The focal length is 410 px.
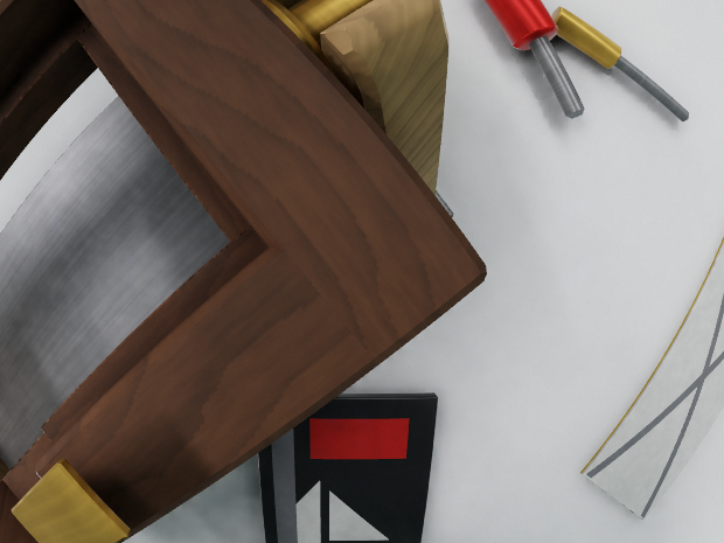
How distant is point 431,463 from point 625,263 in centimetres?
9.5

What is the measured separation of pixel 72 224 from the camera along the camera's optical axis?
0.103m

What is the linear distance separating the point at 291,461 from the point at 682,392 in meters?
0.153

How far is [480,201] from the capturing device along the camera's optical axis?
0.121m

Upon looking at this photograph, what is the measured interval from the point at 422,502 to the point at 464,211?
9.4 centimetres

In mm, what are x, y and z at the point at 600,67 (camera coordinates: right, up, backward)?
(86, 75, -120)

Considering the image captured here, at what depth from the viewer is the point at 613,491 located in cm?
12.8

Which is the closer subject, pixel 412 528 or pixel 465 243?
pixel 465 243

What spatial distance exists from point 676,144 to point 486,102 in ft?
0.274

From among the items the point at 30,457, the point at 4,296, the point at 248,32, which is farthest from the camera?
the point at 4,296

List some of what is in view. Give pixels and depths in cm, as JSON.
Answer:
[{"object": "hinge pin", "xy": [569, 30], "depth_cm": 11.1}, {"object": "thin rectangular sheet", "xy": [644, 472], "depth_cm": 12.9}, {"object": "black rectangular panel", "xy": [342, 479], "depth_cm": 11.9}]

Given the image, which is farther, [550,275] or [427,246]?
[550,275]

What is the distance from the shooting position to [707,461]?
135 mm

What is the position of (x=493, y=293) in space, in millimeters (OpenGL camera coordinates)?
(40, -6, -123)

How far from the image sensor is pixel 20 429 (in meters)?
0.105

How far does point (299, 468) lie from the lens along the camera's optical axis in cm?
11.8

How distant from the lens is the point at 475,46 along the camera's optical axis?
118mm

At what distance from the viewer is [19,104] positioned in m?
0.050
